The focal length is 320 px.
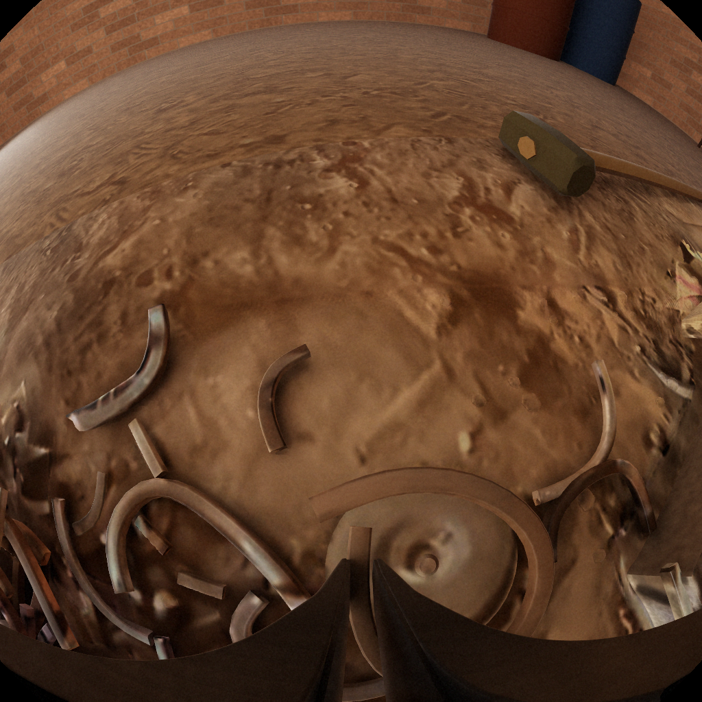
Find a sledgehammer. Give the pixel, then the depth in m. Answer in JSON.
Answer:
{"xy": [553, 154], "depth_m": 0.240}

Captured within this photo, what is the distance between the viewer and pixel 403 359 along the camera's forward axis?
192 mm

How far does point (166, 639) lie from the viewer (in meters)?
0.10

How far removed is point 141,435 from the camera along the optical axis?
0.496ft

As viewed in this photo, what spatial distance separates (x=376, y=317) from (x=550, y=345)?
14.2 cm

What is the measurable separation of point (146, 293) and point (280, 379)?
13.5 cm

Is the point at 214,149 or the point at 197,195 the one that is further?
the point at 214,149

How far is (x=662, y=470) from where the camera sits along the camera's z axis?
147mm

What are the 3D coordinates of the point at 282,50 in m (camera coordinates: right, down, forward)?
(-0.221, -0.965, 0.699)

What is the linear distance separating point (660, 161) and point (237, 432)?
104.1 cm

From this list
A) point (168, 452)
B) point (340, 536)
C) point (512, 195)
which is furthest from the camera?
point (512, 195)

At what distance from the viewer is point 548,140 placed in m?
0.24

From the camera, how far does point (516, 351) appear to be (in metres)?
0.21

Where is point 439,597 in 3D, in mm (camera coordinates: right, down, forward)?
(42, 117, 118)

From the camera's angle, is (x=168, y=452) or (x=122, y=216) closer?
(x=168, y=452)

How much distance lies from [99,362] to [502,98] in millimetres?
749

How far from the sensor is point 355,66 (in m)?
0.53

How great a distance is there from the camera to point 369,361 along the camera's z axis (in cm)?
18.9
